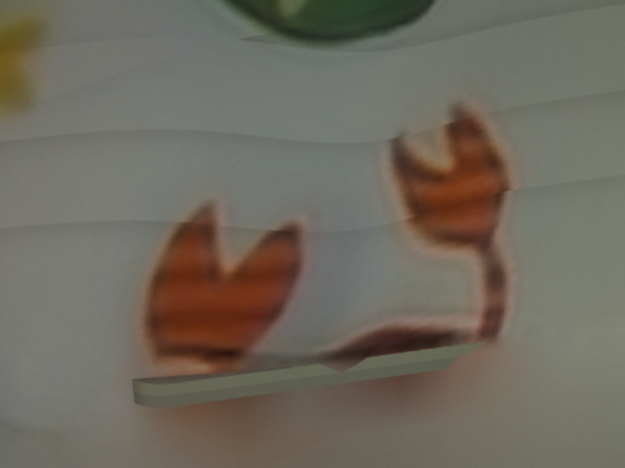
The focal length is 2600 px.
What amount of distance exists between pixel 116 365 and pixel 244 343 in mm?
36

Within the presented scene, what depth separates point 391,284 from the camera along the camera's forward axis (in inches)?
28.38

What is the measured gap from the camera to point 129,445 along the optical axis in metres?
0.708

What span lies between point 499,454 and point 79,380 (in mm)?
130

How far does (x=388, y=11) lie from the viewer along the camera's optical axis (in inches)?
27.35

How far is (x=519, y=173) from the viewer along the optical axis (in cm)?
72.8

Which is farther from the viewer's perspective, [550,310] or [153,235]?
[550,310]

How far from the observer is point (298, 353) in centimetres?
71.5

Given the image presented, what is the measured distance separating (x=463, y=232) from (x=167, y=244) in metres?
0.087

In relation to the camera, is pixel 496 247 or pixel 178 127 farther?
pixel 496 247

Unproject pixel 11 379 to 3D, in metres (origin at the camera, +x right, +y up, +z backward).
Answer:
(-0.081, -0.039, -0.698)

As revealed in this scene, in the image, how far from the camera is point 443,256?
0.727 metres

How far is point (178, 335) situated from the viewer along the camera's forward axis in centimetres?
70.4

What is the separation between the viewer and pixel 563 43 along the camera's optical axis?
723 millimetres

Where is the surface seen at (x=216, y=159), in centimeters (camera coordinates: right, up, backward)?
(-2.6, 2.0, -69.3)

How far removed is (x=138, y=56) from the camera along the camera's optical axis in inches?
26.70

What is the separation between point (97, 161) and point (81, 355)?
0.177ft

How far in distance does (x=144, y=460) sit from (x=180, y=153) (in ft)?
0.284

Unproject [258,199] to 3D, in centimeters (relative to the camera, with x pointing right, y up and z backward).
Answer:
(-1.4, 0.9, -69.7)
